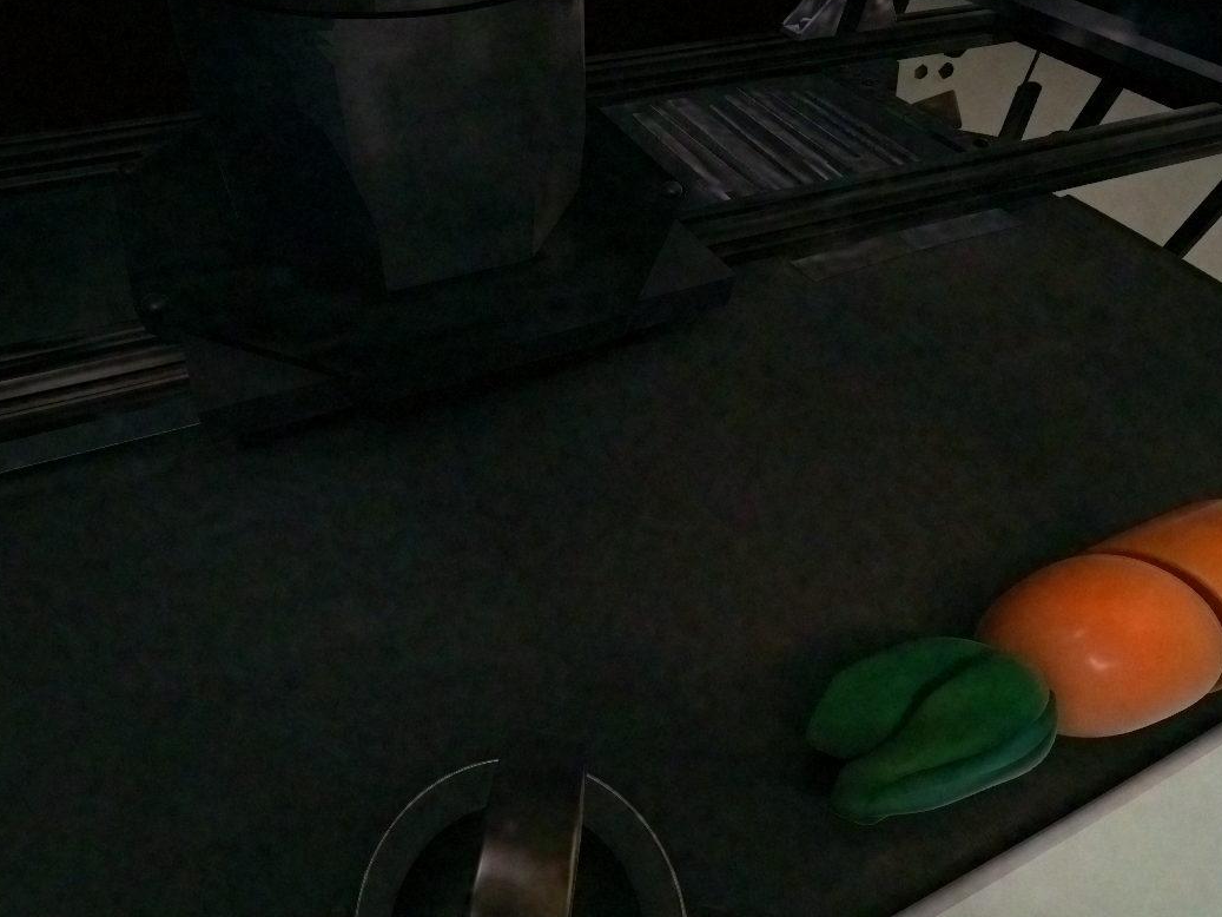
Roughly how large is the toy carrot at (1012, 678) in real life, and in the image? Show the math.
Physical size ~ 8.9 cm
Opposite edges: (824, 753), (1206, 602)
Size in pixels = sqrt((1206 - 824)**2 + (753 - 602)**2) = 411 px
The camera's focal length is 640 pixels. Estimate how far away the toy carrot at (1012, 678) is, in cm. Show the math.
Distance = focal length * physical size / size in pixels = 640 * 8.9 / 411 = 13.9 cm
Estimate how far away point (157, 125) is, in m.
0.313
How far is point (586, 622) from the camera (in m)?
0.177
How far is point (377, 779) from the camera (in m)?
0.152
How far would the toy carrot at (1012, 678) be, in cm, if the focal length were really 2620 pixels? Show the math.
Distance = focal length * physical size / size in pixels = 2620 * 8.9 / 411 = 56.7 cm
